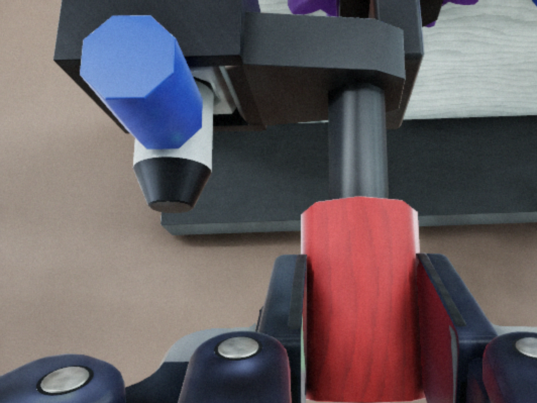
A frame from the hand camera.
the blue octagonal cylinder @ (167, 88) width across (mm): 15
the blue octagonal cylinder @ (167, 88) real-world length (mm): 26
